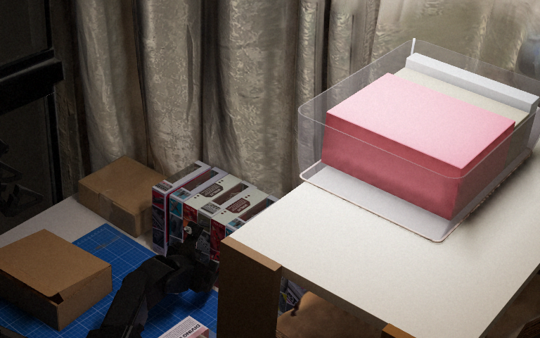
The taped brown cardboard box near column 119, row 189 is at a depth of 6.8 ft.
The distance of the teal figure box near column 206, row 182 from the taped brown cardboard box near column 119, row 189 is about 0.9 ft.
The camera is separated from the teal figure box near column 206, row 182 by 6.3 ft.
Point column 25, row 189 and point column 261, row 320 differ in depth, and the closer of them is point column 261, row 320.
